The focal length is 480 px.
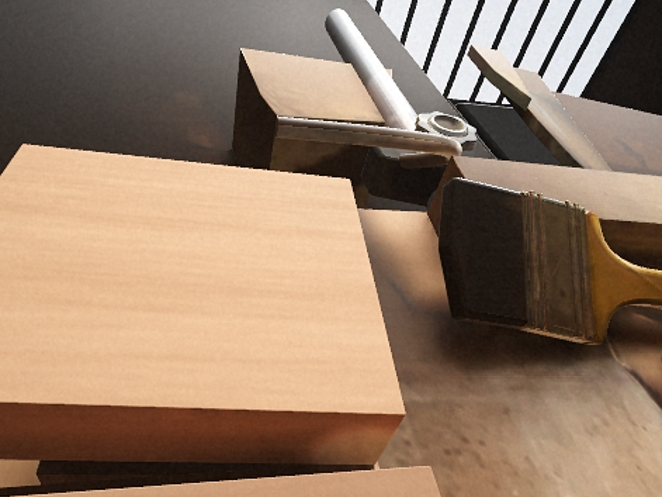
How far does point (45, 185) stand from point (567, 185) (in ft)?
0.817

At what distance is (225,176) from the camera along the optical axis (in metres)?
0.117

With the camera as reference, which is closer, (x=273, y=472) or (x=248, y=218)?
(x=273, y=472)

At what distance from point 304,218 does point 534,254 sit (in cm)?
14.6

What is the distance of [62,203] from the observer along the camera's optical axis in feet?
0.321

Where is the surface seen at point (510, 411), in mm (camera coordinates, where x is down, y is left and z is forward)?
(65, -71, 198)

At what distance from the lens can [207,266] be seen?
0.093m

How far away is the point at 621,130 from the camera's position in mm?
748

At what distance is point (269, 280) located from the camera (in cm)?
9.4

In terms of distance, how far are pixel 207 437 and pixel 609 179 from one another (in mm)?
276

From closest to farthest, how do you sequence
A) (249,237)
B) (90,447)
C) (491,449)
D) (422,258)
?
(90,447), (249,237), (491,449), (422,258)

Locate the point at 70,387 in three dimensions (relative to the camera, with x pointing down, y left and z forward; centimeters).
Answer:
(2.1, 3.9, 6.9)

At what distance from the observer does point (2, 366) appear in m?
0.069

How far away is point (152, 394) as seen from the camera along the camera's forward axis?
7.1 centimetres

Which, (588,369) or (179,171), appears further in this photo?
(588,369)

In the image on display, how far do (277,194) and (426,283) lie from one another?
145 mm

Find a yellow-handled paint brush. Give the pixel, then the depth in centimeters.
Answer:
[550,292], 21.9 centimeters

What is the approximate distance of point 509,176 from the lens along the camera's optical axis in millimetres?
260
